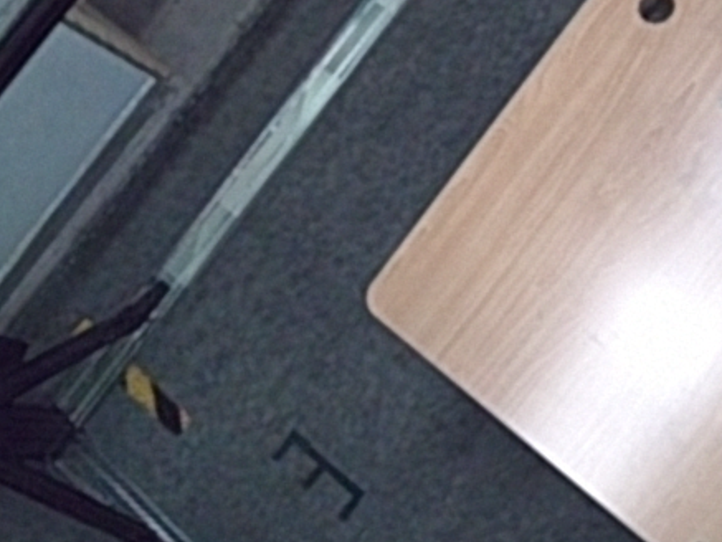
Question: Estimate the camera's range to the spot at (691,45). Measure in meters. Leave out the unit.
Answer: 1.18

Question: Estimate the camera's range to the spot at (397,10). Measure in meters. Leave out the unit.
Answer: 2.02

Question: Estimate the camera's range to the spot at (372,12). Measure in meters. Leave out the unit.
Answer: 2.04

Question: Estimate the camera's range to the spot at (413,258). Measure in meters. Leave out the unit.
Answer: 1.27

Question: Estimate the camera's range to the spot at (536,227). Measure in meters. Leave out the unit.
Answer: 1.22

Question: Estimate the camera's range to the spot at (564,133). Measure in meters. Leave out the unit.
Answer: 1.22

Question: The spot at (698,75) — depth in meters? Leave out the unit.
Answer: 1.17

